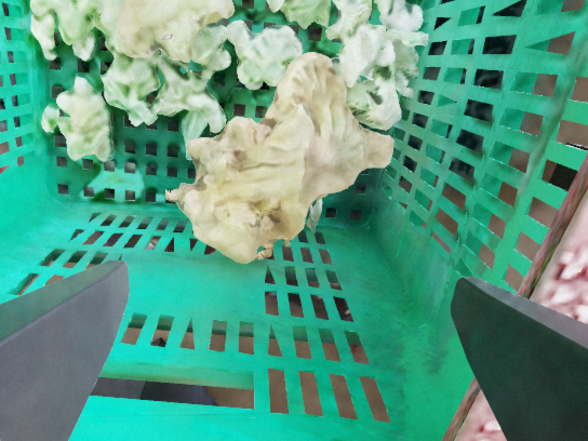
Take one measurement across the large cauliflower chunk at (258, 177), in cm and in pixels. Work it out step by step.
True size ≈ 15.8 cm
Opposite edges: (193, 229), (349, 106)
Size in pixels = √((349 - 193)² + (229 - 106)²) = 199 px
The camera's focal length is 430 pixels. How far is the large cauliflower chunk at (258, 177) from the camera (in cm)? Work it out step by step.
Distance from the camera = focal length · true size / size in pixels = 430 · 15.8 / 199 = 34.1 cm
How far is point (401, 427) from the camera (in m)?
0.20
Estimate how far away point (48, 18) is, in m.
0.35
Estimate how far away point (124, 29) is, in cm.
29.8
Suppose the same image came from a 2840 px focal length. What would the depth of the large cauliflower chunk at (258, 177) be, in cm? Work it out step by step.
Distance from the camera = focal length · true size / size in pixels = 2840 · 15.8 / 199 = 225.5 cm
